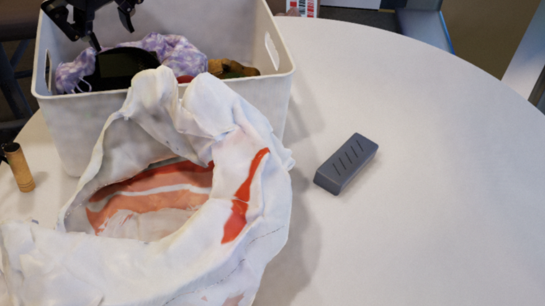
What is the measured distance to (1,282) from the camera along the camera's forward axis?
554 millimetres

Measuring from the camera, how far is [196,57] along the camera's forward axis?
94.4 centimetres

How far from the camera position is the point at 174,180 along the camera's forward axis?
833 mm

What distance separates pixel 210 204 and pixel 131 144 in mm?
219

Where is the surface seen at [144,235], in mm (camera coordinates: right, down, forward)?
(-182, 117, 761)

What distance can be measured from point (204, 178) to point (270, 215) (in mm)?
235

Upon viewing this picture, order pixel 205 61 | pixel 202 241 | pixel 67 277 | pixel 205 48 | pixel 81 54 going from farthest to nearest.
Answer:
1. pixel 205 48
2. pixel 205 61
3. pixel 81 54
4. pixel 202 241
5. pixel 67 277

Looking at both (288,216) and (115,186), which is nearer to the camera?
(288,216)

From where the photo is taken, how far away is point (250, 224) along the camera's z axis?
0.609 m

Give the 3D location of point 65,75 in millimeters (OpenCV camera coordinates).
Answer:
(-333, -125, 867)

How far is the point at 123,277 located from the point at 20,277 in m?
0.100

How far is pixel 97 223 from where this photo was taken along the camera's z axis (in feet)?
2.514

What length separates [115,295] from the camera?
1.775ft

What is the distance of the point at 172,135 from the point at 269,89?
17.4 centimetres

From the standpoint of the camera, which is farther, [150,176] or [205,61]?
[205,61]

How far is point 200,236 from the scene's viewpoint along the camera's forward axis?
0.591 m

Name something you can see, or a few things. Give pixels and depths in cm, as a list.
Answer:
- dark grey block (336, 179): 84.8 cm
- white carrier bag (198, 163): 74.4 cm
- tan cylinder (25, 179): 81.5 cm

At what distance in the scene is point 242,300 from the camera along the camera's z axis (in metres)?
0.628
